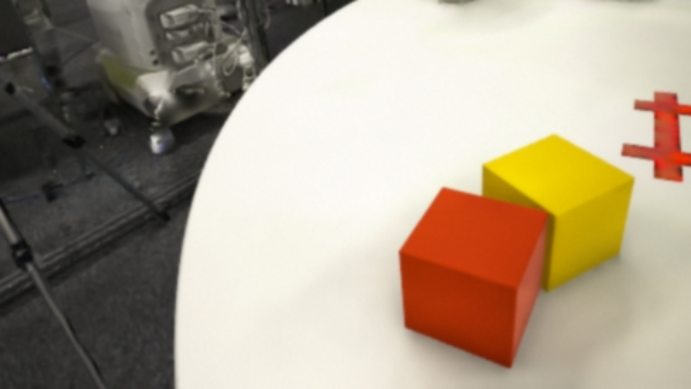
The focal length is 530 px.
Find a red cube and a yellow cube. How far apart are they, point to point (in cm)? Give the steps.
Red cube: at (460, 293), depth ≈ 22.1 cm
Yellow cube: at (542, 172), depth ≈ 26.3 cm
Difference across the image ≈ 6.9 cm
Depth difference = 26.3 - 22.1 = 4.2 cm
Total distance = √(difference across the image² + depth difference²) = √(6.9² + 4.2²) = 8.1 cm
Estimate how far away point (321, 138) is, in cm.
41.2
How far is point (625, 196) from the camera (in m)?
0.25
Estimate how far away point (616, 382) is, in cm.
21.8
